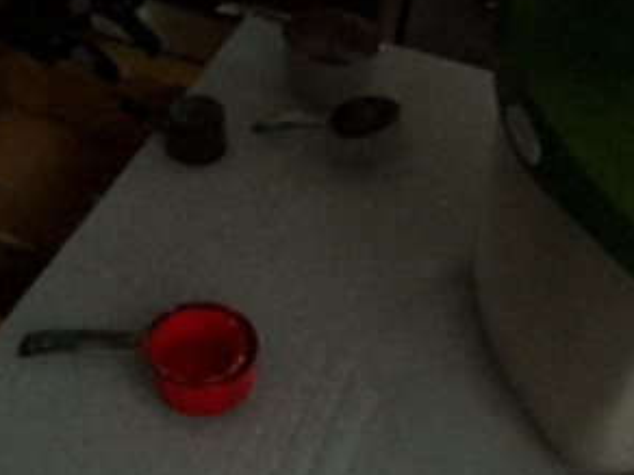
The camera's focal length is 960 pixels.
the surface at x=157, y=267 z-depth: 70.0 cm.
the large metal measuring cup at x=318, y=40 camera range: 90.0 cm.
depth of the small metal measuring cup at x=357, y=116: 81.7 cm.
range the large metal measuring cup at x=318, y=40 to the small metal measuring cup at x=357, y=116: 11.9 cm.
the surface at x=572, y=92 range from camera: 52.4 cm.
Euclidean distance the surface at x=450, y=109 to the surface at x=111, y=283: 35.6 cm.
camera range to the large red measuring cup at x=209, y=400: 59.0 cm.
